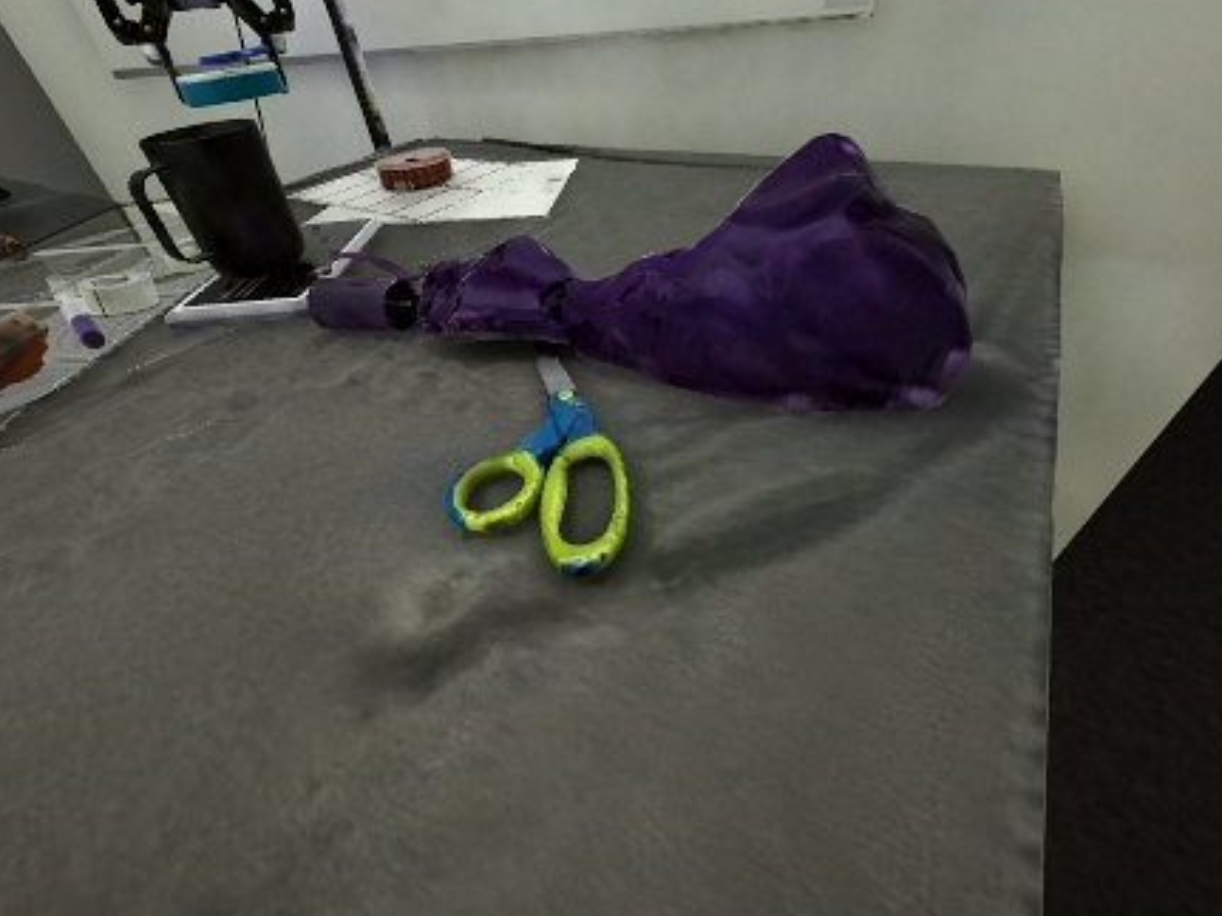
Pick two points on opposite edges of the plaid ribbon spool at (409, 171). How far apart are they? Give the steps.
True span ≈ 9.2 cm
Opposite edges: (377, 178), (450, 163)
Span in the image = √((450 - 377)² + (178 - 163)²) = 75 px
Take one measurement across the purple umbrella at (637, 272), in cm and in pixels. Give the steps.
True span ≈ 40.2 cm
Opposite edges: (309, 272), (960, 272)
Span in the image = 960 - 309 = 651 px
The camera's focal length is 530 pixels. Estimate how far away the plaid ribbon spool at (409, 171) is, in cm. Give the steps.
Depth = focal length · true span / span in the image = 530 · 9.2 / 75 = 65.0 cm
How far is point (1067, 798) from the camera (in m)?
0.730
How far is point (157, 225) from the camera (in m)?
0.389
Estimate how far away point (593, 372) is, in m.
0.325
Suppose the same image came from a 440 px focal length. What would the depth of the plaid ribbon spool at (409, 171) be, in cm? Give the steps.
Depth = focal length · true span / span in the image = 440 · 9.2 / 75 = 54.0 cm
